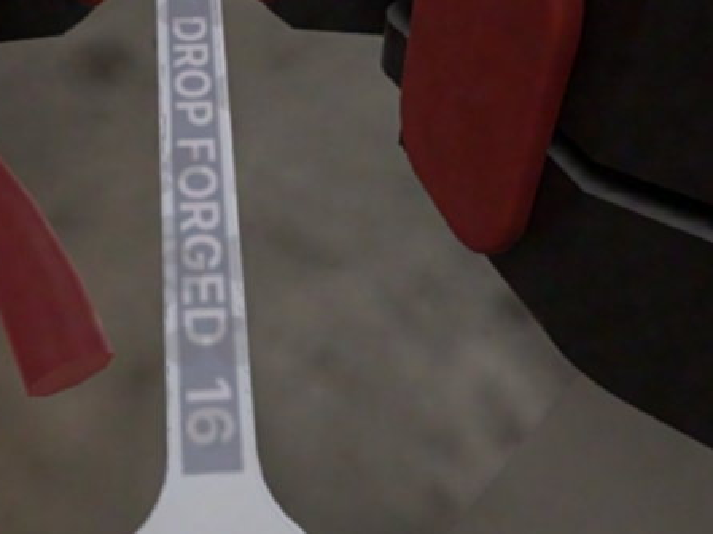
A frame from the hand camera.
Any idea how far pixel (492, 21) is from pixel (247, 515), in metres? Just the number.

0.082

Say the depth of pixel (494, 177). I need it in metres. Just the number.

0.072

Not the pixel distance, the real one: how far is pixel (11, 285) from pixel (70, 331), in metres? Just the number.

0.013

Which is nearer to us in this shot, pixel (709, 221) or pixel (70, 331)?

pixel (709, 221)

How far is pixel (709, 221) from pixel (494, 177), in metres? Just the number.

0.017

